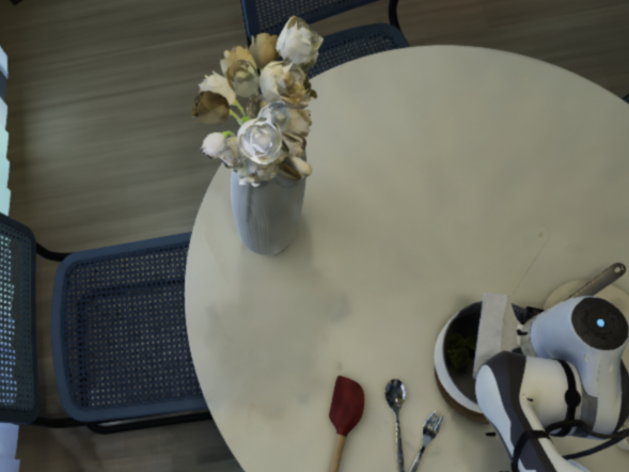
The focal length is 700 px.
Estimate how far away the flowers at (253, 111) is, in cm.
98.6
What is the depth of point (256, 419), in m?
1.363
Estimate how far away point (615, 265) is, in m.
1.278
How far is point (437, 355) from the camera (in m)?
1.302
